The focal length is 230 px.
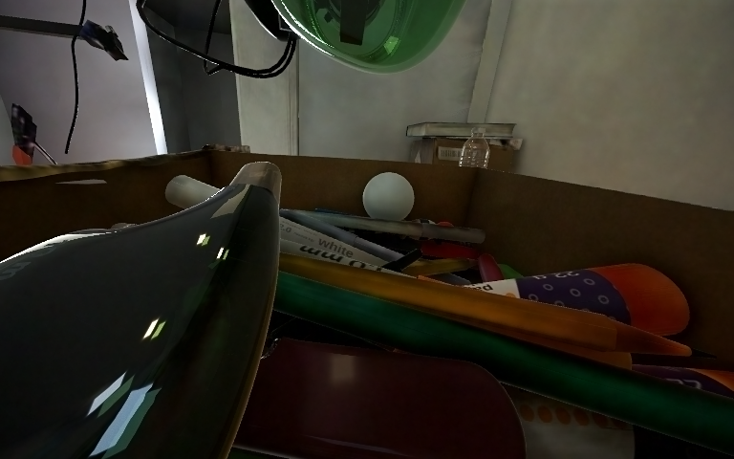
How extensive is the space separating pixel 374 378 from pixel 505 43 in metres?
0.928

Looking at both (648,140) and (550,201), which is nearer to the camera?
(550,201)

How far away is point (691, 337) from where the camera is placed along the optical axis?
0.072 m

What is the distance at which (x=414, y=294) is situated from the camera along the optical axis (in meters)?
0.054

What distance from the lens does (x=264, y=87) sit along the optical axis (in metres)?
0.630

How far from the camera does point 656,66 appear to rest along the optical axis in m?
0.329

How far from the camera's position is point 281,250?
73 mm

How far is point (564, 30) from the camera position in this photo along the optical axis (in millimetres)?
475

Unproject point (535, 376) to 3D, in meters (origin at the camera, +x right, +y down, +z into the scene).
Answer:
(0.033, 0.029, 0.044)

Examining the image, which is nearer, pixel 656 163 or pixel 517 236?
pixel 517 236

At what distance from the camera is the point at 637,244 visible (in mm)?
87

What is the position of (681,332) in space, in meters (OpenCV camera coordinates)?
(0.103, 0.034, 0.074)

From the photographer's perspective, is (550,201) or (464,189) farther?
(464,189)

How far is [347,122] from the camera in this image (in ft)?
2.293

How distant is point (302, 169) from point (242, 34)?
2.195ft

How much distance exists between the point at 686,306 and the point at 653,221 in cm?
3.0

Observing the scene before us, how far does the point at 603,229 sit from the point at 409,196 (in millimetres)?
100
